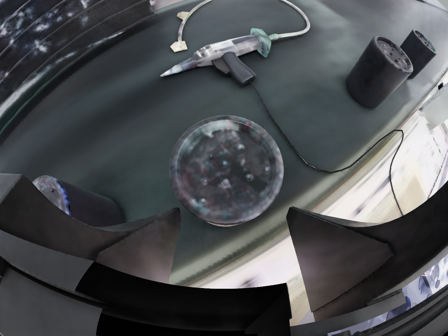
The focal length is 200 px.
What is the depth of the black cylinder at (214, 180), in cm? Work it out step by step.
True size: about 7.1 cm
Opposite edges: (186, 209), (265, 130)
Size in the image = sqrt((265 - 186)^2 + (209 - 130)^2) = 112 px
Distance from the camera = focal length * true size / size in the image = 200 * 7.1 / 112 = 12.7 cm
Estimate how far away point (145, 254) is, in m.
0.074
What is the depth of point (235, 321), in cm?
2.9
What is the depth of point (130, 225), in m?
0.073
